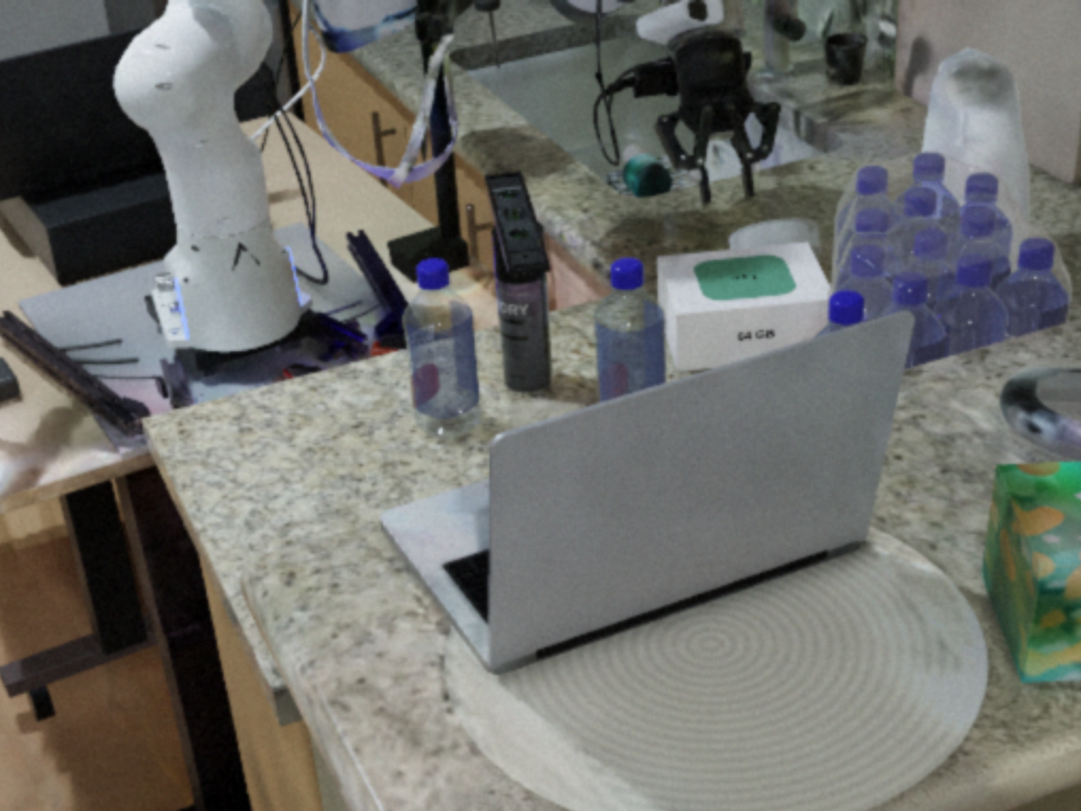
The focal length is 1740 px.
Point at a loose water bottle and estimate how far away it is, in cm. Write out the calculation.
Location: (616, 322)
Edge pixels: (596, 343), (663, 341)
Apparent span = √((663 − 596)² + (343 − 341)²) = 67 px
Physical span ≈ 6.3 cm
Depth = focal length × physical span ÷ apparent span = 1740 × 6.3 ÷ 67 = 163.6 cm
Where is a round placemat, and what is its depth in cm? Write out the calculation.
Location: (741, 724)
Edge pixels: (489, 761), (985, 642)
Apparent span = √((985 − 489)² + (761 − 642)²) = 510 px
Physical span ≈ 35.7 cm
Depth = focal length × physical span ÷ apparent span = 1740 × 35.7 ÷ 510 = 121.8 cm
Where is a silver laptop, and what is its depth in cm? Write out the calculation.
Location: (741, 507)
Edge pixels: (419, 582), (893, 417)
Apparent span = √((893 − 419)² + (582 − 417)²) = 502 px
Physical span ≈ 36.7 cm
Depth = focal length × physical span ÷ apparent span = 1740 × 36.7 ÷ 502 = 127.2 cm
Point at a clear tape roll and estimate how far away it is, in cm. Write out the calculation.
Location: (752, 239)
Edge pixels: (736, 230), (819, 238)
Apparent span = √((819 − 736)² + (238 − 230)²) = 83 px
Physical span ≈ 9.0 cm
Depth = focal length × physical span ÷ apparent span = 1740 × 9.0 ÷ 83 = 188.7 cm
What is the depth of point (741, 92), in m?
1.916
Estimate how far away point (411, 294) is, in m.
2.253
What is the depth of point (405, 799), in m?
1.131
